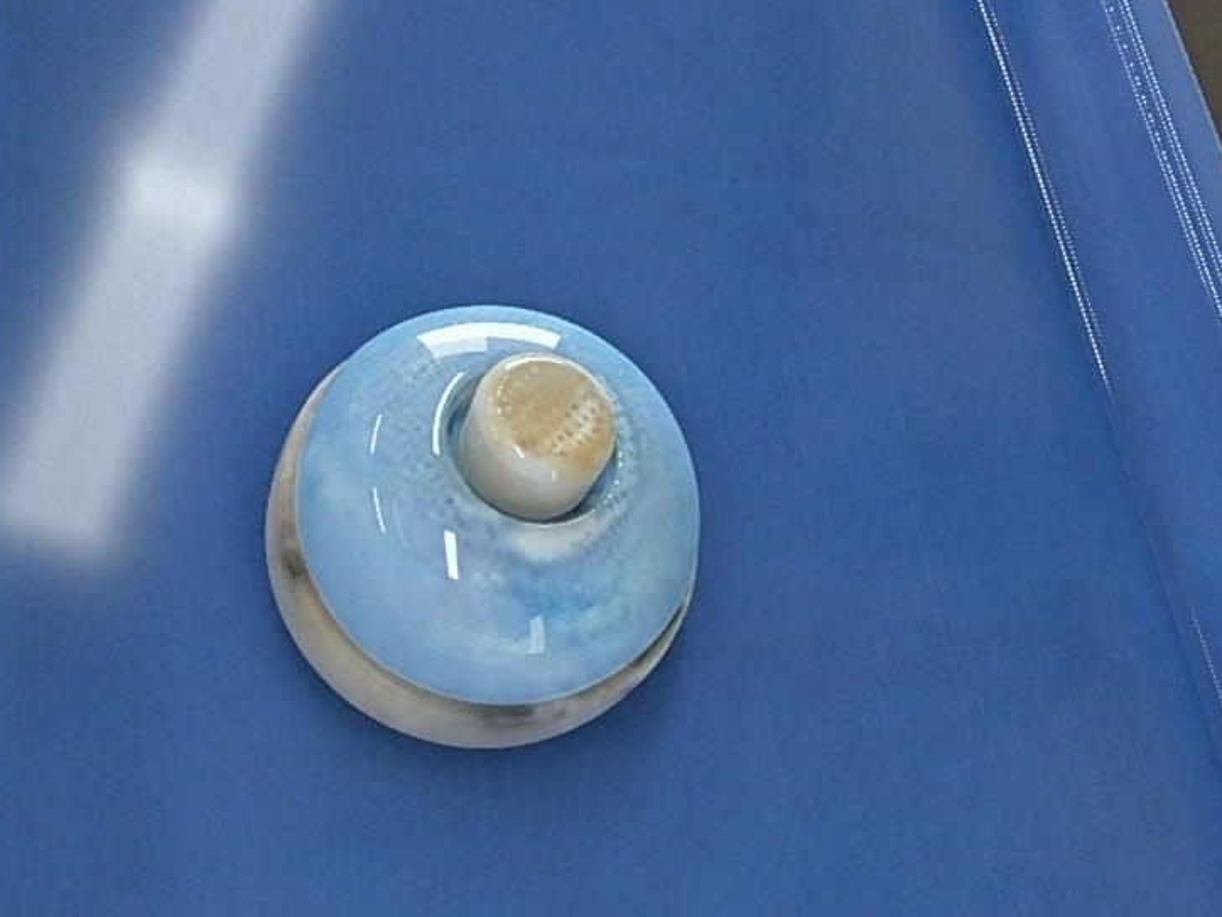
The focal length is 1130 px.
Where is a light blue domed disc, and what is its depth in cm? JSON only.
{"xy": [443, 539], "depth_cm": 14.1}
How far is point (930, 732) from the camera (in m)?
0.19
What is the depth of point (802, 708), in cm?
18.6
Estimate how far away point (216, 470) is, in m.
0.17
